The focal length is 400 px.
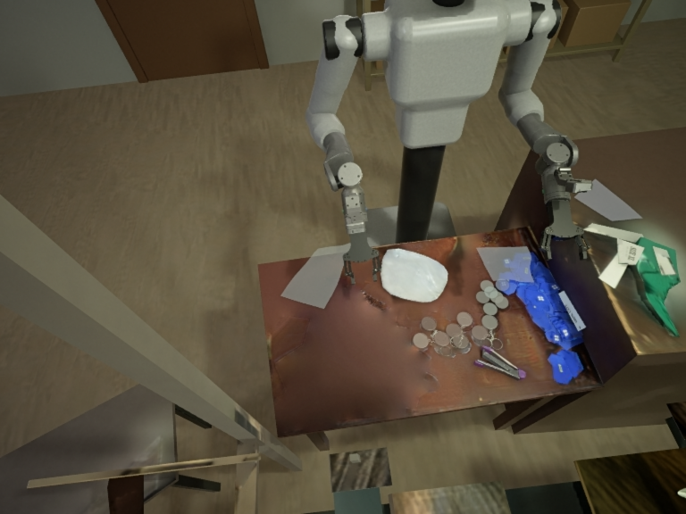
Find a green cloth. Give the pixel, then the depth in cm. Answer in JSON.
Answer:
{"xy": [656, 280], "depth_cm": 89.3}

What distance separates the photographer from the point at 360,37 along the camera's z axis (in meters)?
0.91

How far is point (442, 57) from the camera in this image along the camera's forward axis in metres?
0.91

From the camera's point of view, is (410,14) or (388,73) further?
(388,73)

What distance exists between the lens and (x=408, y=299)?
1.14 m

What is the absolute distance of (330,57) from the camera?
0.94 m

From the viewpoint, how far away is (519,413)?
1355 mm

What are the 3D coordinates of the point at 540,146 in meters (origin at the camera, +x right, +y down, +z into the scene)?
(0.523, -0.292, 1.068)

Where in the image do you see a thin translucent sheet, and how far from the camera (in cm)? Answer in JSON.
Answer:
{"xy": [512, 265], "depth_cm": 117.2}

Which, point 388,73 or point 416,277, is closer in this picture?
point 388,73

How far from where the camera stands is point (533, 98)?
1140 mm

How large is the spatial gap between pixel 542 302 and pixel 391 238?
2.738 ft

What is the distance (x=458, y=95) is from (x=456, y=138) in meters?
0.17

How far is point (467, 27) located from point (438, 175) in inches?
19.97

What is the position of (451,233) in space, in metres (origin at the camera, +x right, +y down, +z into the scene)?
(0.495, -0.108, 1.843)

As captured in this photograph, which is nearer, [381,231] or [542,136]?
[542,136]

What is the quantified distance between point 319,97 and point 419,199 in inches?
19.44

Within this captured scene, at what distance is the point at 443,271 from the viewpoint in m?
1.18

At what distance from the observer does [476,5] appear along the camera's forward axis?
86.7 centimetres
